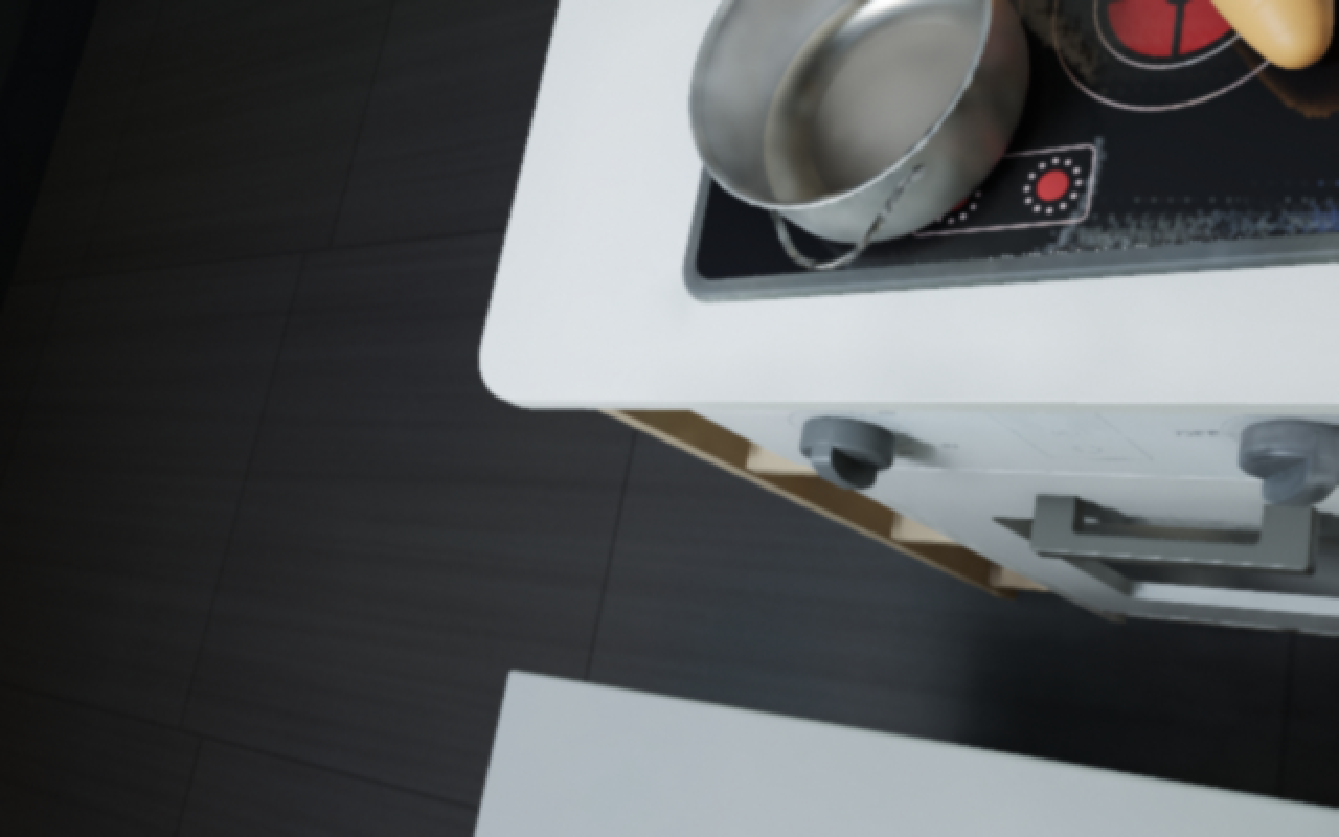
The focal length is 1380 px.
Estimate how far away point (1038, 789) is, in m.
0.54
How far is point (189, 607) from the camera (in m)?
1.66
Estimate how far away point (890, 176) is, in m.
0.46
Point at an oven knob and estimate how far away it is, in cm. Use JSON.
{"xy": [1304, 478], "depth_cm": 44.7}
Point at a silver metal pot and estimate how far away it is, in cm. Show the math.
Position in the image: (863, 78)
Endpoints: (693, 134), (1014, 134)
Size in pixels = 1014 − 693 = 321 px
Real size ≈ 11.6 cm
Distance from the camera = focal length × real size ÷ size in pixels = 1380 × 11.6 ÷ 321 = 49.9 cm
